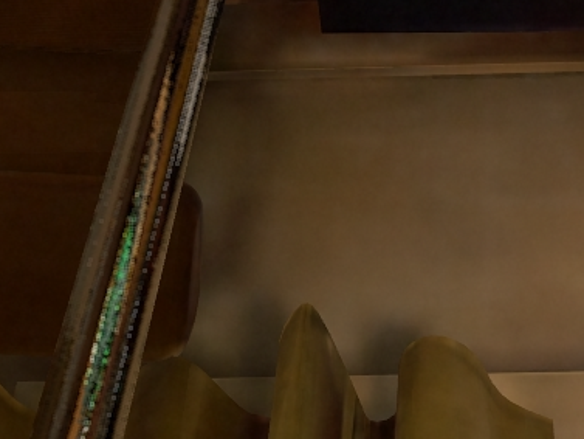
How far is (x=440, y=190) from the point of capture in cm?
179.5

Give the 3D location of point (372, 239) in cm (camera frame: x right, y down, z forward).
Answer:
(10.1, 2.5, 175.0)

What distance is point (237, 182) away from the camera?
185.2cm

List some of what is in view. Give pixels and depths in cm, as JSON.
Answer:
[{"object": "metallic clothes rack", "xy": [118, 284], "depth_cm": 42.8}]

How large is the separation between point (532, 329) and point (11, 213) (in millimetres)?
613

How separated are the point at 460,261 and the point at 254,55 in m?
0.415

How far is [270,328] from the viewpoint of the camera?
1.672 meters

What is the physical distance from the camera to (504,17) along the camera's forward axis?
137.7cm

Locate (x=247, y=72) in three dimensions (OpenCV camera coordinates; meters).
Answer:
(-0.059, -0.195, 1.868)

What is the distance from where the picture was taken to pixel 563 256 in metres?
1.689

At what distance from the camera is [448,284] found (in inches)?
66.23

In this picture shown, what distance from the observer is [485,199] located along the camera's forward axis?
177.3cm

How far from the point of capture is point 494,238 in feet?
5.658
